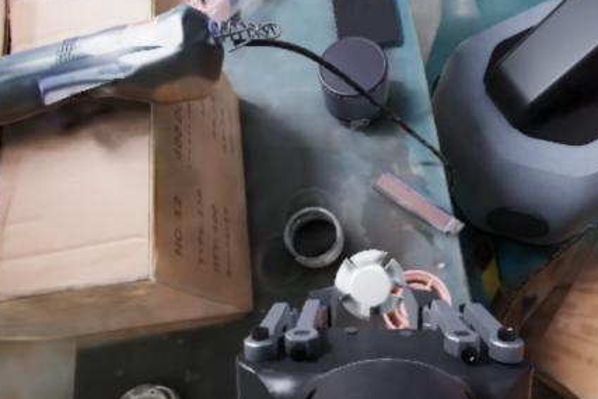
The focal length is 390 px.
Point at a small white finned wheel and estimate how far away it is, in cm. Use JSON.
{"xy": [366, 293], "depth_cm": 23.0}
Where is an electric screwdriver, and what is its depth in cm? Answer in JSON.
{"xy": [137, 66], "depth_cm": 21.1}
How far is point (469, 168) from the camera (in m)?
0.865
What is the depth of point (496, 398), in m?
0.107
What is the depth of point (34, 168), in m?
0.250
